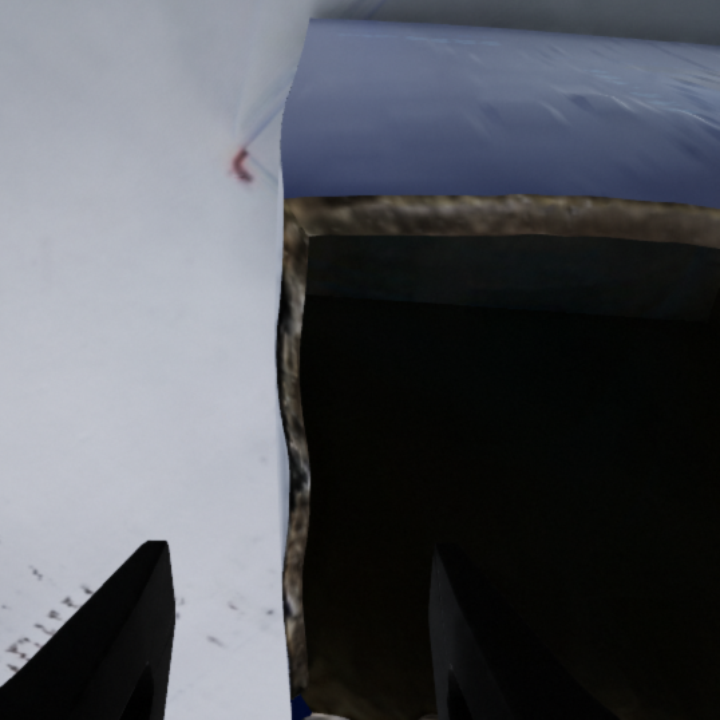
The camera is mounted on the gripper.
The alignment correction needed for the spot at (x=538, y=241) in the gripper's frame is 7.7 centimetres right and 1.8 centimetres down.
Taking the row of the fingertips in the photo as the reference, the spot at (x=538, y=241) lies above it.
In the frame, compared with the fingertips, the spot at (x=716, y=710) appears lower.
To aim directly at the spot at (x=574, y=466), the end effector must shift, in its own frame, down.
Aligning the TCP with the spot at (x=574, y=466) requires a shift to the right.
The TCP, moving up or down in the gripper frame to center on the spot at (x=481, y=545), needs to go 4.2 centimetres down.
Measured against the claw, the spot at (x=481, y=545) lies right.
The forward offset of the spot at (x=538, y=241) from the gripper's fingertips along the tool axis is 16.7 centimetres.
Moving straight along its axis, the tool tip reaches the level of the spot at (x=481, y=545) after 5.1 centimetres.
